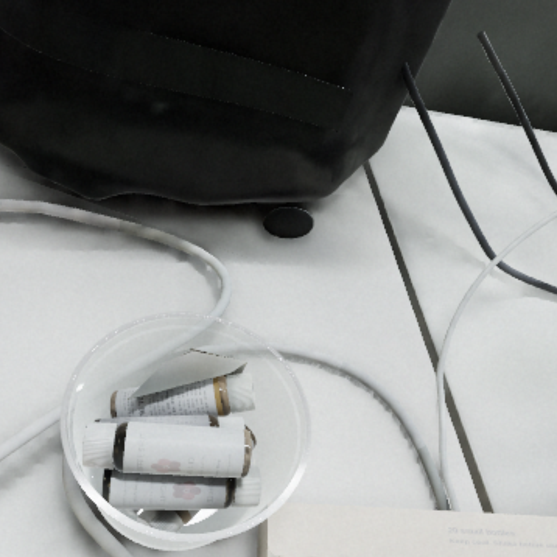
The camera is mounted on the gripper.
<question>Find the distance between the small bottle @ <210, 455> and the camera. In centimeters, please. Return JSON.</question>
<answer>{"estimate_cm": 22.6}</answer>
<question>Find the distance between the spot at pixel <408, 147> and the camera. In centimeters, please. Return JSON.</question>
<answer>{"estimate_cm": 57.4}</answer>
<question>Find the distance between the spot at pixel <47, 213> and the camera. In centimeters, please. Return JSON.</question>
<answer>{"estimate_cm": 36.5}</answer>
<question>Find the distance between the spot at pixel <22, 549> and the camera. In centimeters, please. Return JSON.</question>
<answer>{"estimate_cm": 23.3}</answer>
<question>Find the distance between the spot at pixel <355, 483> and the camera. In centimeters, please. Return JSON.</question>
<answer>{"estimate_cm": 31.0}</answer>
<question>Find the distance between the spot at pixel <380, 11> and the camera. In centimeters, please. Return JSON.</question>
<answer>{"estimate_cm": 38.1}</answer>
